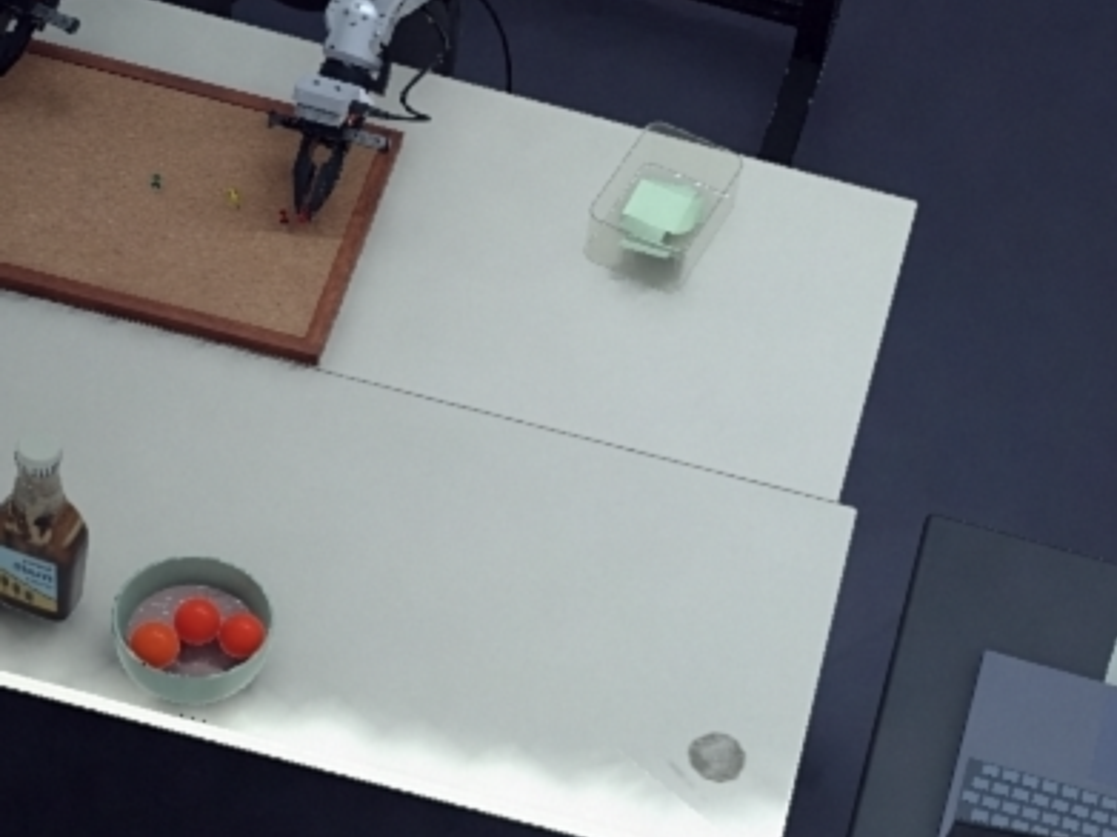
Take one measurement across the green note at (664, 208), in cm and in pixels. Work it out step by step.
Physical size ≈ 6.5 cm
Endpoints: (631, 198), (697, 218)
Apparent size = √((697 − 631)² + (218 − 198)²) = 69 px
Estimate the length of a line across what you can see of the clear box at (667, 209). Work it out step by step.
Physical size ≈ 11.2 cm
Endpoints: (613, 174), (713, 239)
Apparent size = √((713 − 613)² + (239 − 174)²) = 119 px
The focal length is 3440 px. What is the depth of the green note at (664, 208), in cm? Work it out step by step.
Distance from the camera = focal length × physical size / apparent size = 3440 × 6.5 / 69 = 324.1 cm
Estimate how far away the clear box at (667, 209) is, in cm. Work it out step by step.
Distance from the camera = focal length × physical size / apparent size = 3440 × 11.2 / 119 = 323.8 cm
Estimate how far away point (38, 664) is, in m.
2.786
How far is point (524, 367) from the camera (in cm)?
309.2
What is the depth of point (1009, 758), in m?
3.105
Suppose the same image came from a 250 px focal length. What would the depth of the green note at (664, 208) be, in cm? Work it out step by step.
Distance from the camera = focal length × physical size / apparent size = 250 × 6.5 / 69 = 23.6 cm
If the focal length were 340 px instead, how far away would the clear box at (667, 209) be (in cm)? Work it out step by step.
Distance from the camera = focal length × physical size / apparent size = 340 × 11.2 / 119 = 32.0 cm
